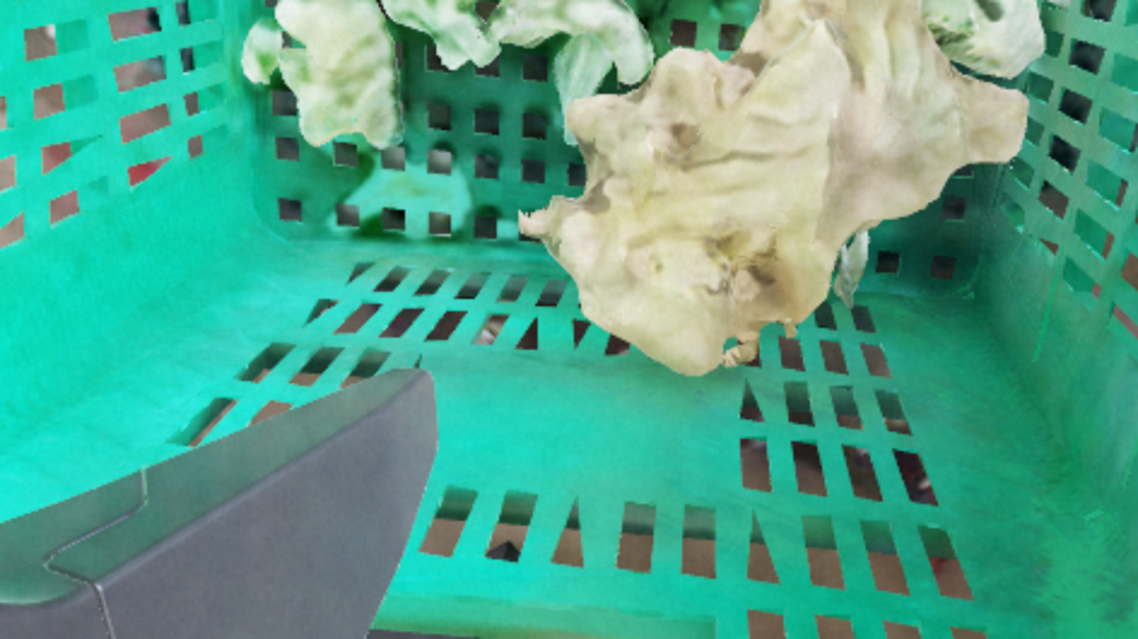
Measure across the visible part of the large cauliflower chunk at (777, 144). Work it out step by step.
True size ~ 15.8 cm
Opposite edges: (581, 300), (928, 24)
Size in the image = sqrt((928 - 581)**2 + (300 - 24)**2) = 443 px
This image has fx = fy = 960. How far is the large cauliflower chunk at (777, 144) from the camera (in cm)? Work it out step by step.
Distance from the camera = focal length * true size / size in the image = 960 * 15.8 / 443 = 34.2 cm
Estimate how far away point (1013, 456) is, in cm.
30.5
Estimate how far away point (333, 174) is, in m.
0.410
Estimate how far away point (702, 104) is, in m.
0.336
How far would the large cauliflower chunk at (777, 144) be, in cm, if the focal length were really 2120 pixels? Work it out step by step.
Distance from the camera = focal length * true size / size in the image = 2120 * 15.8 / 443 = 75.6 cm
